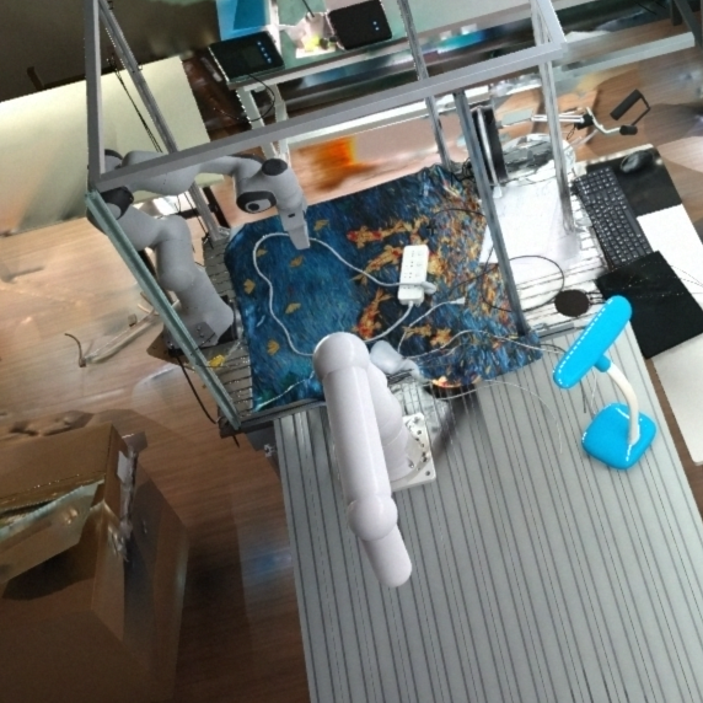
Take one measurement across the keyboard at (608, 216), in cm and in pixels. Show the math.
True size ~ 13.1 cm
Endpoints: (592, 224), (630, 206)
Apparent size = sqrt((630 - 592)**2 + (224 - 206)**2) = 42 px
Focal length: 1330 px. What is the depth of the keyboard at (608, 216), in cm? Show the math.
Depth = focal length * true size / apparent size = 1330 * 13.1 / 42 = 414.8 cm
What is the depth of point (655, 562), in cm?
325.0
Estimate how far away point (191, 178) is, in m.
3.58
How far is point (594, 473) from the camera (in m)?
3.44
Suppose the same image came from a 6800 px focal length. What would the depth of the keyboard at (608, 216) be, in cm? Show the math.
Depth = focal length * true size / apparent size = 6800 * 13.1 / 42 = 2121.0 cm
